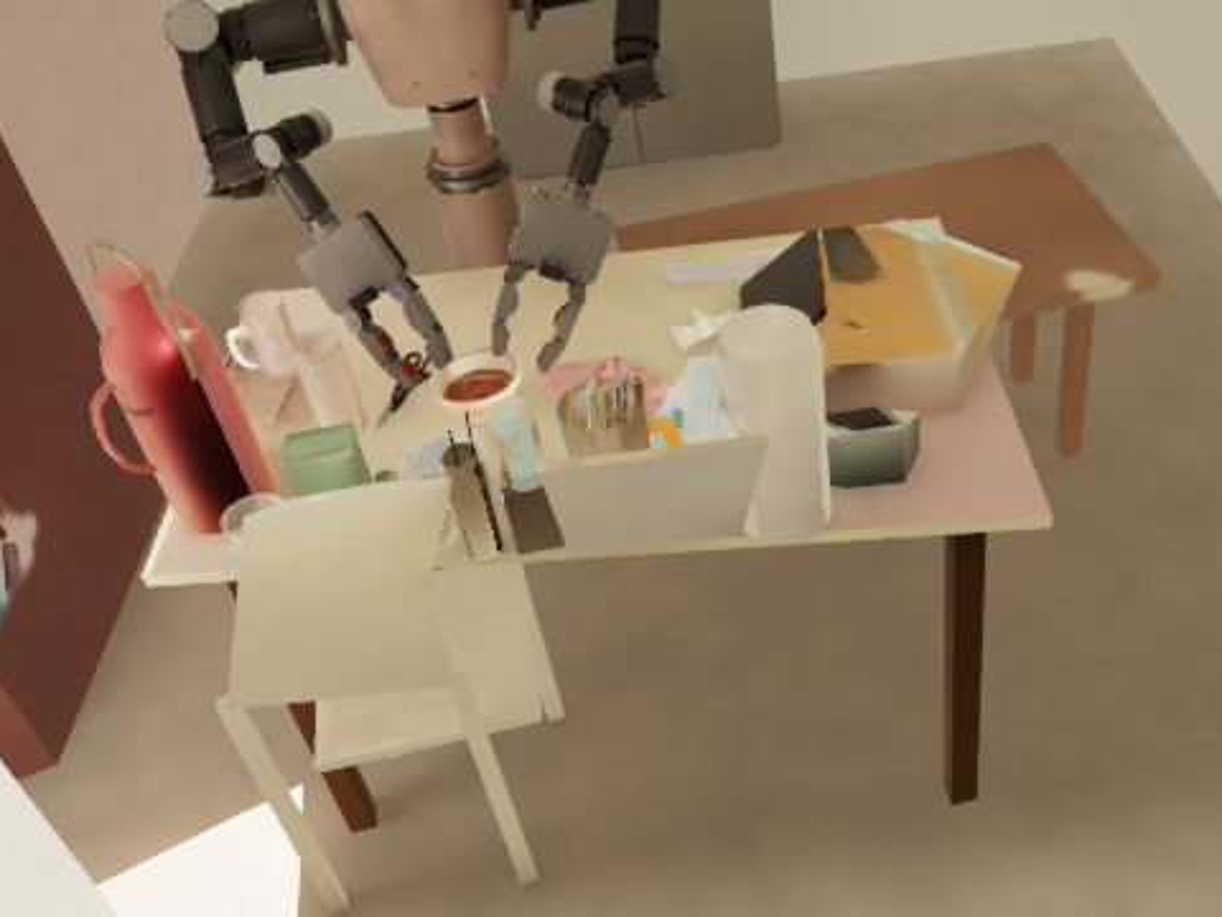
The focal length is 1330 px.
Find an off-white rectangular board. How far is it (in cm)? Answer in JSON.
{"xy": [640, 492], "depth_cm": 172.7}
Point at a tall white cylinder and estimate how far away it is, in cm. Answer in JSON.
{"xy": [762, 345], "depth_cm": 170.8}
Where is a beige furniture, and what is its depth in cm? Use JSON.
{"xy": [388, 658], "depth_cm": 195.8}
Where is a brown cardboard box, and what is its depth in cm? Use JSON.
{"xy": [955, 312], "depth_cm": 211.4}
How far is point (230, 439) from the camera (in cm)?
196.2
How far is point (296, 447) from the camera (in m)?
1.879
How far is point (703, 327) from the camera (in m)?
2.273
